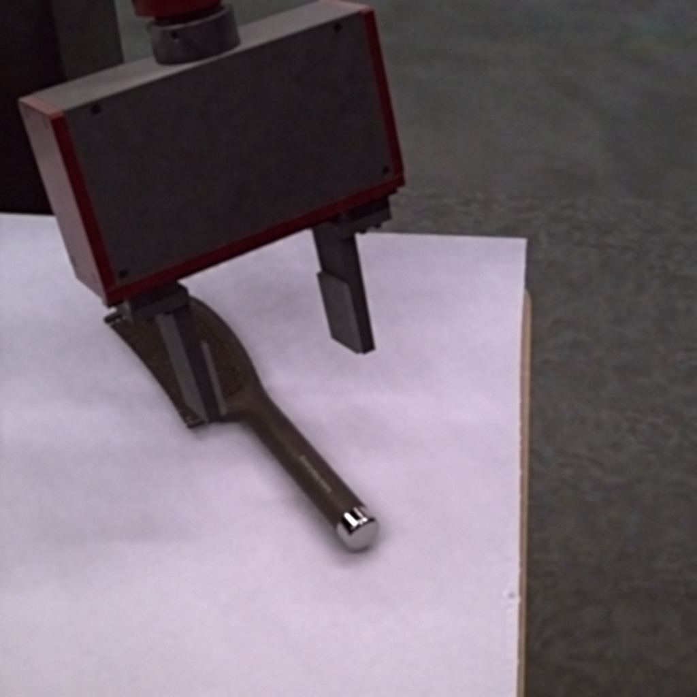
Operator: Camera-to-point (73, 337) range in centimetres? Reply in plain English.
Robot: 72.0cm.
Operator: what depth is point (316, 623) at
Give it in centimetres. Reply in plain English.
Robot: It's 58.4cm away.
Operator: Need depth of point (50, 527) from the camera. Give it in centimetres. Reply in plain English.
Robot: It's roughly 62.6cm from the lens.
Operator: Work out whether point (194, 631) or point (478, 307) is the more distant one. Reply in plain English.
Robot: It would be point (478, 307).
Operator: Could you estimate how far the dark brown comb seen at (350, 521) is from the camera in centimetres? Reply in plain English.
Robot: Approximately 59.7cm.
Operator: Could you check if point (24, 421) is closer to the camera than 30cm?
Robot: No.
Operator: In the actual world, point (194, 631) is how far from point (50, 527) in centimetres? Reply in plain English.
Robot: It's about 9.5cm.
